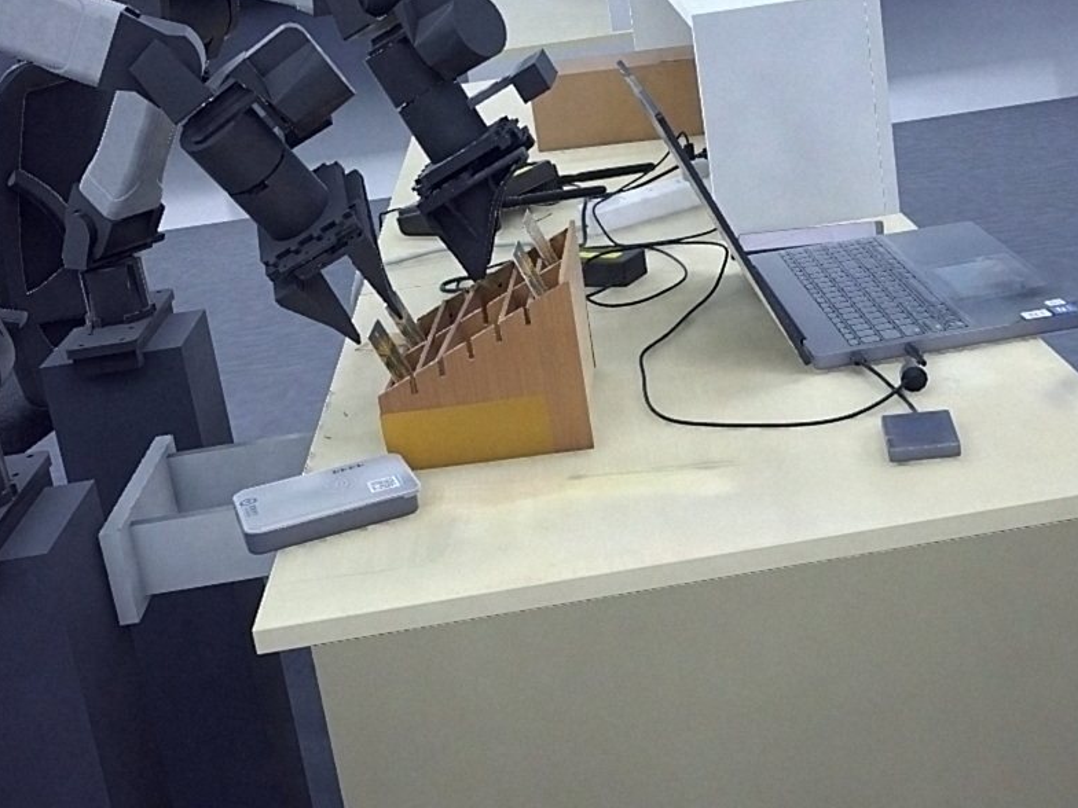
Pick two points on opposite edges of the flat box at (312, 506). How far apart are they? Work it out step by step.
Real size ≈ 12.7 cm
Opposite edges: (239, 525), (417, 480)
Apparent size = √((417 - 239)² + (525 - 480)²) = 184 px
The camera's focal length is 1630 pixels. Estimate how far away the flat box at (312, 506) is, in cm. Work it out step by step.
Distance from the camera = focal length × real size / apparent size = 1630 × 12.7 / 184 = 112.5 cm
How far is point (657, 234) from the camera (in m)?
1.878
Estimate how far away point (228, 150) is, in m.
1.162
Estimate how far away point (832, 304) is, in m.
1.470
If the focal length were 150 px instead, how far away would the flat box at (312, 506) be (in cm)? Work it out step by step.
Distance from the camera = focal length × real size / apparent size = 150 × 12.7 / 184 = 10.4 cm
